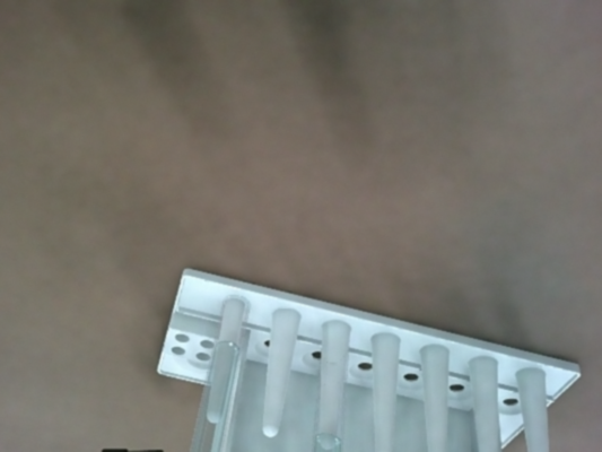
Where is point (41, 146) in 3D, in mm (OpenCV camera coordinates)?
(-116, -36, 328)

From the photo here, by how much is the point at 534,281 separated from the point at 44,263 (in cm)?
25.2

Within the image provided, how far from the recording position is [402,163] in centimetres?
31.5

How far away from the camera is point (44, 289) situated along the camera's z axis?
1.339 feet

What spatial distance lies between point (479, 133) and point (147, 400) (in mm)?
299

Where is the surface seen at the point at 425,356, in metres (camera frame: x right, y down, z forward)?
(0.067, 0.070, 0.400)

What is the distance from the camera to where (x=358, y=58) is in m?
0.279

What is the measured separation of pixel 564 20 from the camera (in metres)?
0.260

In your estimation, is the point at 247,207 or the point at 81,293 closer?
the point at 247,207

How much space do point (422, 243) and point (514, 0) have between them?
5.07 inches

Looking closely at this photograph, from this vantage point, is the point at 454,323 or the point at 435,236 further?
the point at 454,323

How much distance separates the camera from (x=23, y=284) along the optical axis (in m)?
0.406

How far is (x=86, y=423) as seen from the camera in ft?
1.713

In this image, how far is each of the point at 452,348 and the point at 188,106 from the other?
7.85 inches

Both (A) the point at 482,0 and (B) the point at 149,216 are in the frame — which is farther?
(B) the point at 149,216

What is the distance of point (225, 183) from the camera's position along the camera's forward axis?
33.4 centimetres

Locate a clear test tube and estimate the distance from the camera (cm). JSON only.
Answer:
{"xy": [219, 394], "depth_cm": 34.7}

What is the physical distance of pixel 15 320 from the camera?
0.434m
